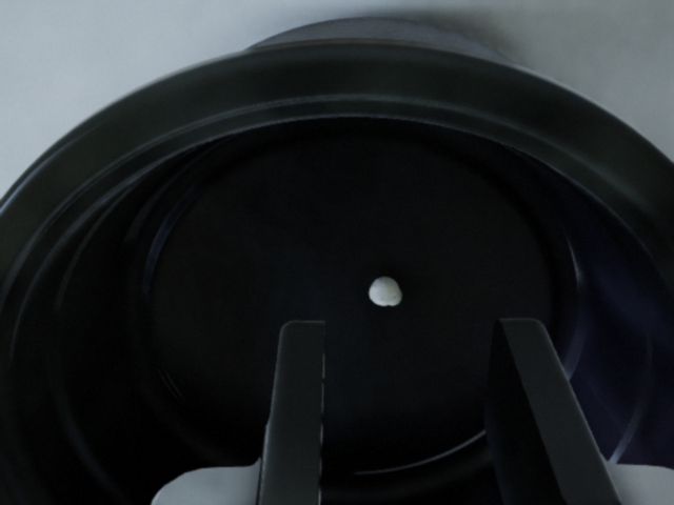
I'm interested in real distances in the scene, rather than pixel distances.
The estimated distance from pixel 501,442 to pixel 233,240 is 11 centimetres.
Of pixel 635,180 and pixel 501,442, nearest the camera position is pixel 501,442.
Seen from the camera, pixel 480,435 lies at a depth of 24 centimetres.
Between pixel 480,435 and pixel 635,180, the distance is 12 centimetres.
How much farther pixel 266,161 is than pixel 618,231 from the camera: 3 centimetres.
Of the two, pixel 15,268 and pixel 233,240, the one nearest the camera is pixel 15,268.
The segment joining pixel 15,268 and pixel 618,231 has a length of 13 centimetres.
